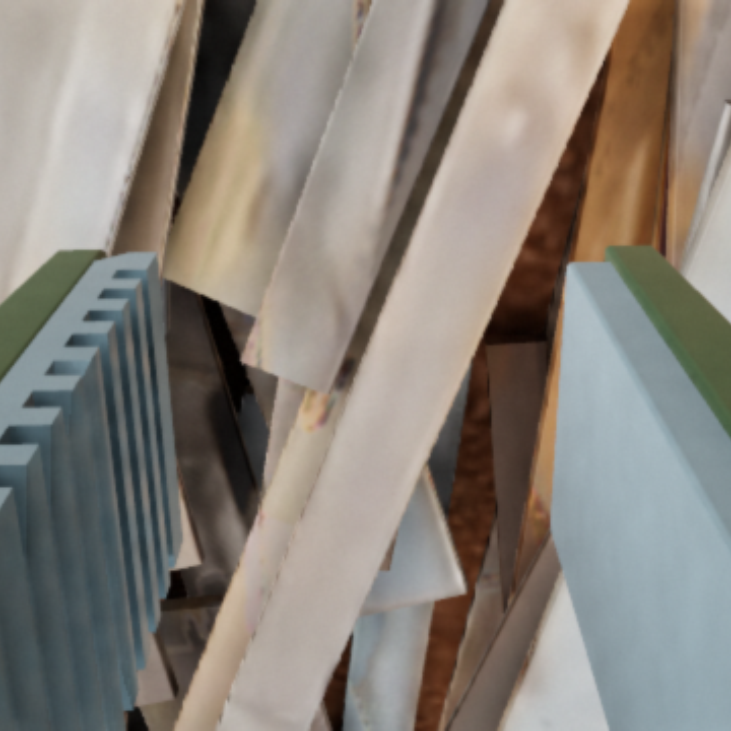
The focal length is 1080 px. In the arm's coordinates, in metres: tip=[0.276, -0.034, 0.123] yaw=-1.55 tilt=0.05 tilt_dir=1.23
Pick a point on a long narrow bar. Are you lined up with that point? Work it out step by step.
Long narrow bar: pixel (472, 269)
Spot straight below the gripper: (399, 129)
Offset right in the picture ≈ 0.014 m
Offset up in the picture ≈ -0.026 m
Picture right, in the arm's axes = (cos(yaw), sin(yaw)) = (cos(-1.55), sin(-1.55)) = (0.021, -1.000)
Picture up, in the arm's axes = (-sin(yaw), cos(yaw)) = (1.000, 0.021)
Move = offset right × picture right + offset up × picture up = 0.014 × (0.021, -1.000) + (-0.026) × (1.000, 0.021) = (-0.026, -0.015) m
New position = tip + move = (0.276, -0.034) + (-0.026, -0.015) = (0.250, -0.049) m
Distance to move = √((-0.026)² + (-0.015)²) = 0.030 m
Lined up (within 0.02 m)? 0.030 ≥ 0.02, so no
